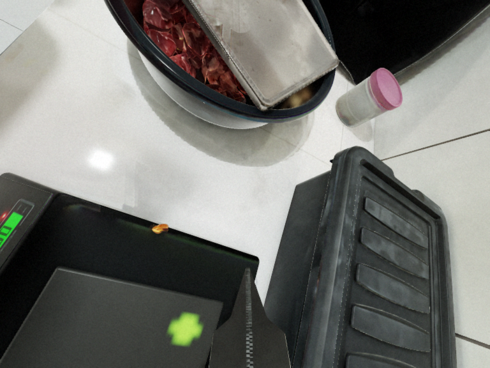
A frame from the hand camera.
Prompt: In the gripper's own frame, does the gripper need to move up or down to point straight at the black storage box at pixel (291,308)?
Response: Down.

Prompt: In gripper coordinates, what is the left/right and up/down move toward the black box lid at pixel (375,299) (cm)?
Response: Right 17.1 centimeters, then down 15.7 centimeters.

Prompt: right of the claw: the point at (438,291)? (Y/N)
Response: Y.

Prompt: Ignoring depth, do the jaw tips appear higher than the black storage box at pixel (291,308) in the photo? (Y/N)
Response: Y.

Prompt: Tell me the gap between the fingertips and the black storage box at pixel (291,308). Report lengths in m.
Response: About 0.211 meters.

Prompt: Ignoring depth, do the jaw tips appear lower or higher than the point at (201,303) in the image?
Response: Higher.

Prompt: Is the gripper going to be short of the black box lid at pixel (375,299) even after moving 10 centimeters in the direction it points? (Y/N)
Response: N.

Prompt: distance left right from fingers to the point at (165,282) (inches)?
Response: Left 3.3 inches.

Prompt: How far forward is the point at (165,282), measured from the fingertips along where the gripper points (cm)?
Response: About 5.8 centimeters.

